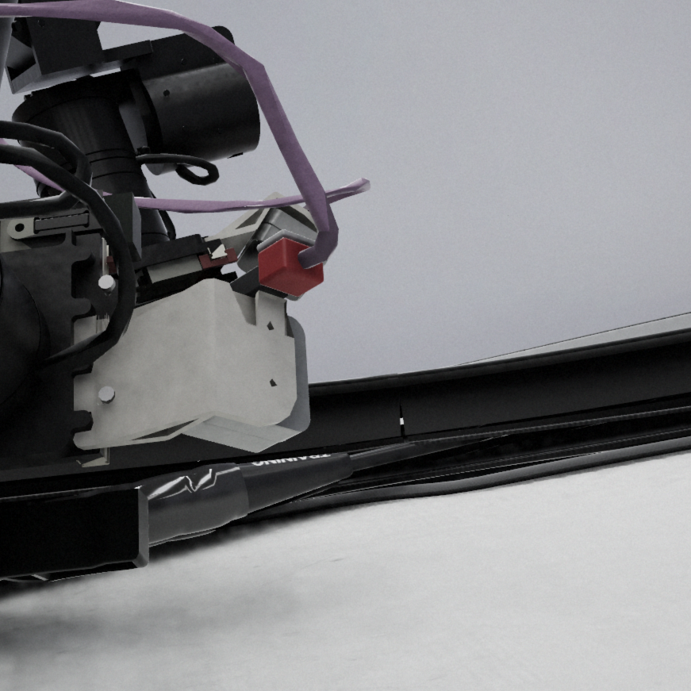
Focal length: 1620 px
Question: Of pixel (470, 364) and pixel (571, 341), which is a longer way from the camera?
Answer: pixel (571, 341)

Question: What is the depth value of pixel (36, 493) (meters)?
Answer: 0.699

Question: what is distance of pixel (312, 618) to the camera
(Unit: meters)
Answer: 0.498

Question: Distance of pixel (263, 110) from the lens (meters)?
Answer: 0.487

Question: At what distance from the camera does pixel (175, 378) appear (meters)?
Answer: 0.505

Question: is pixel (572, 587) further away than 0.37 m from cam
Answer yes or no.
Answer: yes

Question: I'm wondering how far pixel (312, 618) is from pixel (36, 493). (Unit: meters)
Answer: 0.237

